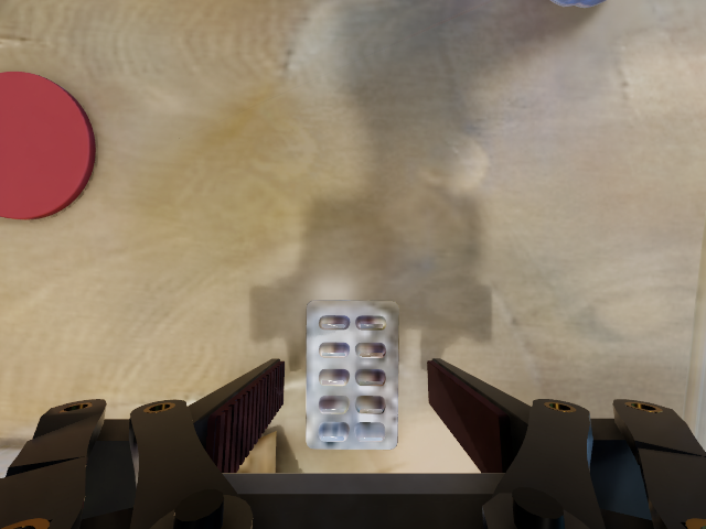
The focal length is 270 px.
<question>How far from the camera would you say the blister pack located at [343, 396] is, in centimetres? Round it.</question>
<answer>17</answer>
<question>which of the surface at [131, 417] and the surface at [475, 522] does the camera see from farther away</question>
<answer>surface at [131, 417]</answer>
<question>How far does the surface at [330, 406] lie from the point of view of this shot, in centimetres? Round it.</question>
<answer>16</answer>
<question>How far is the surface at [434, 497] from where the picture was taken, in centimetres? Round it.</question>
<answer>4</answer>
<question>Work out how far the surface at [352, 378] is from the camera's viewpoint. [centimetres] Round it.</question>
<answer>17</answer>
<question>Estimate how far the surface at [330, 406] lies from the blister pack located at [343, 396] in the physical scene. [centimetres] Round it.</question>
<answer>1</answer>
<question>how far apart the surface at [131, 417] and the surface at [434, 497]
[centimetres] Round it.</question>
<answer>6</answer>
